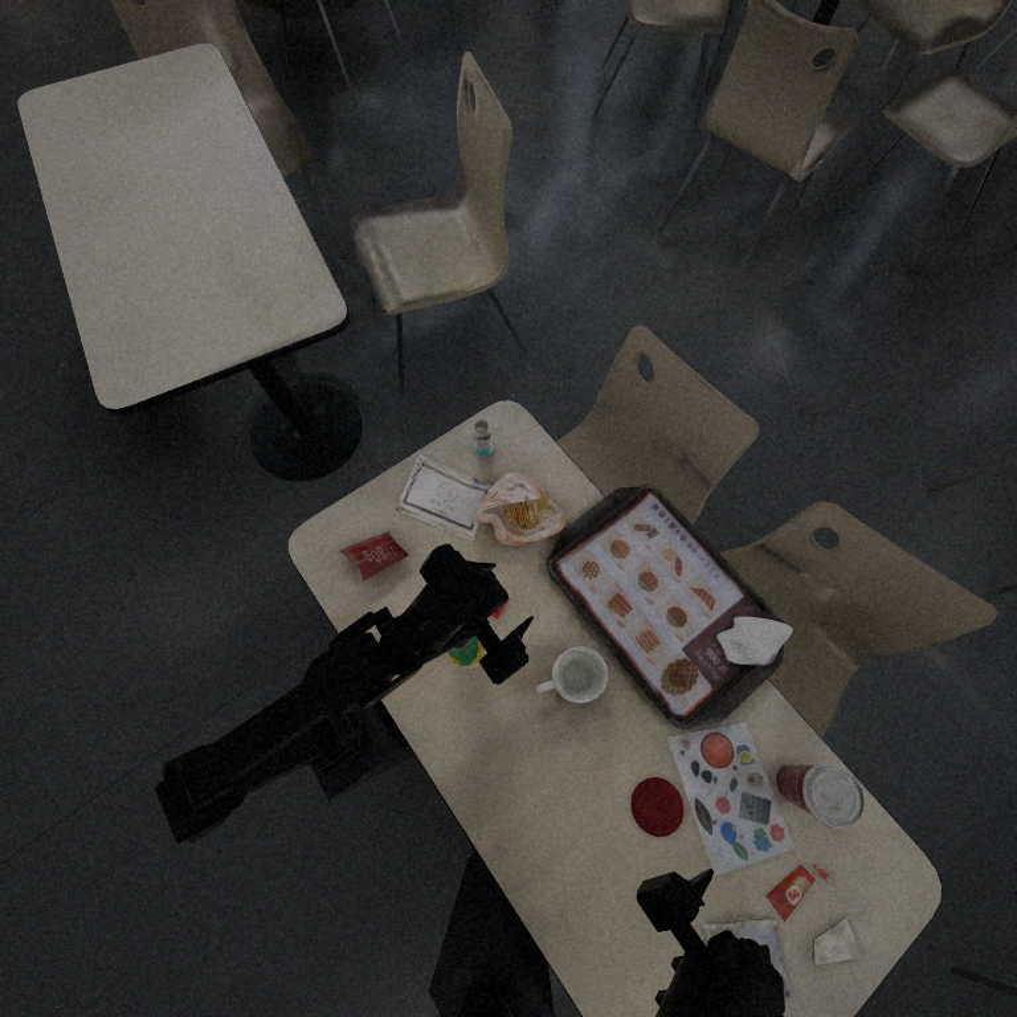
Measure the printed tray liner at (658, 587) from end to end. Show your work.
True span ≈ 36.4 cm
Edge pixels: (606, 523), (730, 677)
Span in pixels = √((730 − 606)² + (677 − 523)²) = 198 px
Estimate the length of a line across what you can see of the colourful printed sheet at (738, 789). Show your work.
True span ≈ 14.1 cm
Edge pixels: (691, 806), (767, 780)
Span in pixels = √((767 − 691)² + (806 − 780)²) = 80 px
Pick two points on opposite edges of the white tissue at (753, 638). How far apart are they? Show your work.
True span ≈ 8.6 cm
Edge pixels: (751, 664), (756, 617)
Span in pixels = √((756 − 751)² + (664 − 617)²) = 47 px
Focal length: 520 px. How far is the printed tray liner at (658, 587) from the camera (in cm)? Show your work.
Depth = focal length × true span / span in pixels = 520 × 36.4 / 198 = 95.6 cm
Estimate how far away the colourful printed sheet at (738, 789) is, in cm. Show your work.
Depth = focal length × true span / span in pixels = 520 × 14.1 / 80 = 91.7 cm
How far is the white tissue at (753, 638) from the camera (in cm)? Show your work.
Depth = focal length × true span / span in pixels = 520 × 8.6 / 47 = 95.1 cm
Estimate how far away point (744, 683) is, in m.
0.941
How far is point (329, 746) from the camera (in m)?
0.785
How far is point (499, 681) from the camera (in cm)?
65.2
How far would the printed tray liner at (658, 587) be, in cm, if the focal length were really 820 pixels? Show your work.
Depth = focal length × true span / span in pixels = 820 × 36.4 / 198 = 150.7 cm
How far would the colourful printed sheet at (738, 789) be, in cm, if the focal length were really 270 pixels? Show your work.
Depth = focal length × true span / span in pixels = 270 × 14.1 / 80 = 47.6 cm
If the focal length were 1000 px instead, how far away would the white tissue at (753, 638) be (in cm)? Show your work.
Depth = focal length × true span / span in pixels = 1000 × 8.6 / 47 = 183.0 cm
